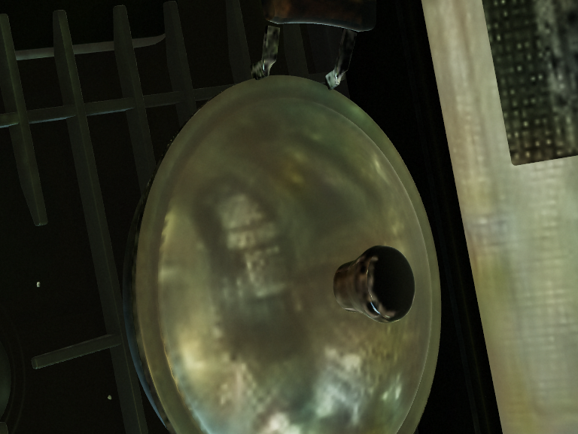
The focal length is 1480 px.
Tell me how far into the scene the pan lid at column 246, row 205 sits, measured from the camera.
Roughly 0.861 metres
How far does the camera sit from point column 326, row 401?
Roughly 0.886 metres
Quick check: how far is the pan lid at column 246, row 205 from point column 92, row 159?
Roughly 0.106 metres
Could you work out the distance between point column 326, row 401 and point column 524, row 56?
Roughly 0.264 metres
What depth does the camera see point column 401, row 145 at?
Roughly 1.084 metres
